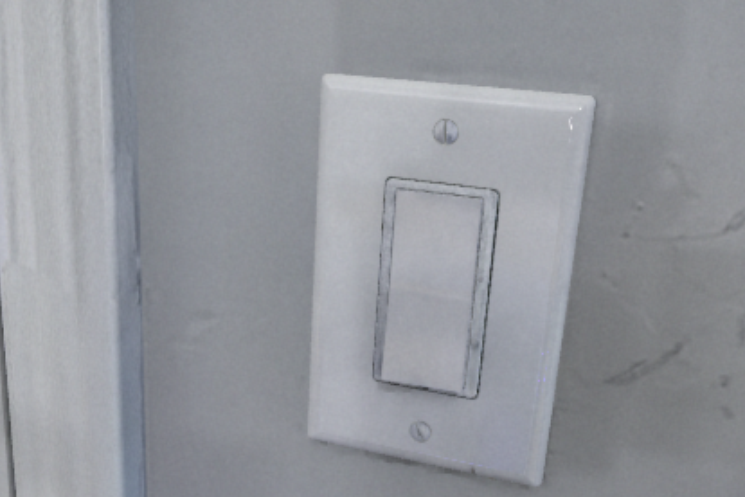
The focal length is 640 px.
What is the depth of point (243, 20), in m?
0.20
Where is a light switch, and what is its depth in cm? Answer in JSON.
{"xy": [360, 126], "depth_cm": 18.8}
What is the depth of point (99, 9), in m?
0.19
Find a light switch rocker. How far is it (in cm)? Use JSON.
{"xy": [420, 243], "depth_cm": 18.9}
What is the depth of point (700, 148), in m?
0.17
